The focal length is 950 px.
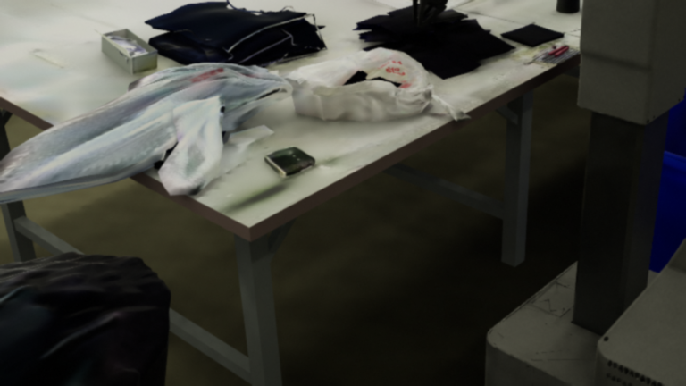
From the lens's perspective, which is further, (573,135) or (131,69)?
(573,135)

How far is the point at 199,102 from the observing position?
1.891m

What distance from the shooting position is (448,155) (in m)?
3.546

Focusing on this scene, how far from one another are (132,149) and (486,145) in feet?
6.622

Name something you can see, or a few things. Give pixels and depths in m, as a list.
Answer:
- dark fabric panel [222, 32]: 2.373 m
- white plastic bag [366, 102]: 1.994 m
- translucent plastic bag [154, 129]: 1.849 m

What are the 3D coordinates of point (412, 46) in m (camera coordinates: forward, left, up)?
(2.351, -0.171, 0.362)

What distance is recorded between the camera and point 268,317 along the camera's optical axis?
2.114 meters

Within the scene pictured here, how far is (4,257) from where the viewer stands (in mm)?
3059

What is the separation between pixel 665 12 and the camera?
1763mm

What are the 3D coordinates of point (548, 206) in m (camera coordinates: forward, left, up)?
(3.178, -0.686, -0.046)

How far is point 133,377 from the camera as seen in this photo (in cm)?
158.3

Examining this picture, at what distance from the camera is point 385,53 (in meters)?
2.203

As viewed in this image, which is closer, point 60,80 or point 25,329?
point 25,329

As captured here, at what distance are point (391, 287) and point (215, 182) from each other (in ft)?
3.644

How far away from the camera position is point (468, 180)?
3.363m

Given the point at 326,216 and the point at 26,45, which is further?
the point at 326,216

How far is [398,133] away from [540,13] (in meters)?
0.828

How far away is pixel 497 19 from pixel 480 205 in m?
0.604
